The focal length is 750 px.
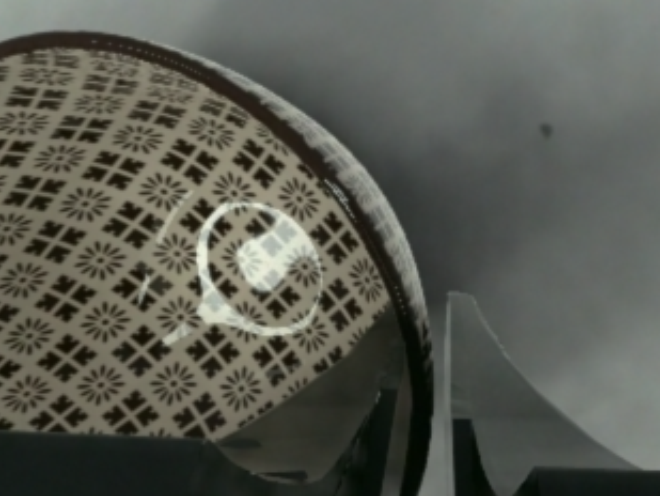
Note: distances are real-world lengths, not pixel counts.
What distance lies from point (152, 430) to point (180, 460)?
16.6 centimetres

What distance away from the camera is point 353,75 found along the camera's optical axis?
0.565ft

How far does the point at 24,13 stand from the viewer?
0.211 m

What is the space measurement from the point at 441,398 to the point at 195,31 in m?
0.111

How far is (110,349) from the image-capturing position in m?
0.195

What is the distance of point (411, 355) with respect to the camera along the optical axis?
116 mm

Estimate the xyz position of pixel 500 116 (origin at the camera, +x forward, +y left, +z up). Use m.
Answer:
(0.159, -0.037, 0.029)

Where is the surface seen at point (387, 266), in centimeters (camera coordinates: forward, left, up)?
(11.2, -0.9, -0.3)

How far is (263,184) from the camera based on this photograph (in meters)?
0.177

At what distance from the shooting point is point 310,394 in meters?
0.092

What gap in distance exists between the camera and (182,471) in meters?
0.032

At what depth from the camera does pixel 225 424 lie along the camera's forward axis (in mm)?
192

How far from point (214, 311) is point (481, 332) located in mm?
97

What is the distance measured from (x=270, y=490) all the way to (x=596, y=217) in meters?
0.129

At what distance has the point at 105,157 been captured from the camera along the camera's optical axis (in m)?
0.176

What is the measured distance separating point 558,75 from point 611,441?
0.087m

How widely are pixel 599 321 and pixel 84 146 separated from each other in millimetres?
121

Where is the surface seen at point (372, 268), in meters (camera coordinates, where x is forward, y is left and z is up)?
(0.168, -0.010, -0.005)
